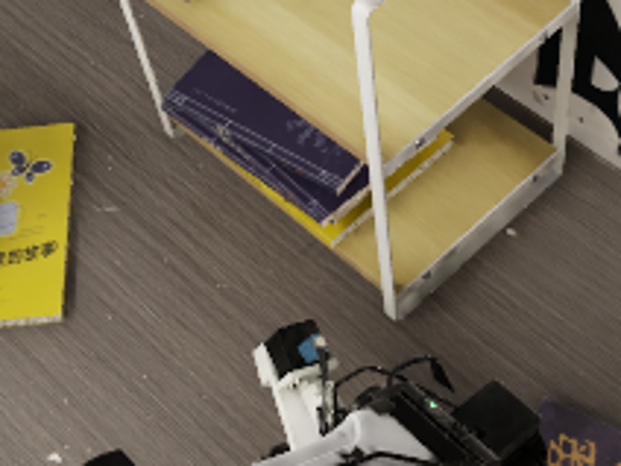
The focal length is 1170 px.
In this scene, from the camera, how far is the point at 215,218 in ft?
3.428

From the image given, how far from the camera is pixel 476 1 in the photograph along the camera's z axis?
0.875 meters

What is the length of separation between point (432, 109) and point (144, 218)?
33.4cm

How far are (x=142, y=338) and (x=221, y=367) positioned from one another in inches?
2.97

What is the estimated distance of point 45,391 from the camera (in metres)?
0.965

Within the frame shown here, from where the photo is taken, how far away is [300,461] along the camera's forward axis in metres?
0.555

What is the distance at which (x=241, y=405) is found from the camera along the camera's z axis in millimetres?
944

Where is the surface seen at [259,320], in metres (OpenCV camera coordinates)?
(-0.043, 0.074, 0.985)

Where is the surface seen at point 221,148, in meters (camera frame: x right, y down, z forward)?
(-0.078, -0.073, 1.012)

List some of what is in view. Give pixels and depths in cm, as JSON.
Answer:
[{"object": "yellow book", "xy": [350, 221], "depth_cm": 97.1}, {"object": "dark blue book", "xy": [279, 177], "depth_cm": 96.6}, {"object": "wooden shelf", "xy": [332, 27], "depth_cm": 87.4}]

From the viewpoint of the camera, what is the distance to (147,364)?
3.185ft

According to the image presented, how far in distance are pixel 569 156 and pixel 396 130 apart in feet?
0.944

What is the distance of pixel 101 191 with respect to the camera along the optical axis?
1.072m

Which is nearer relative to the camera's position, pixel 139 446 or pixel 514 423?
pixel 514 423

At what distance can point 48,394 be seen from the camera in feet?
3.161

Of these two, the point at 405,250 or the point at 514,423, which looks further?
the point at 405,250

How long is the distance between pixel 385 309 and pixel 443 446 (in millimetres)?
349
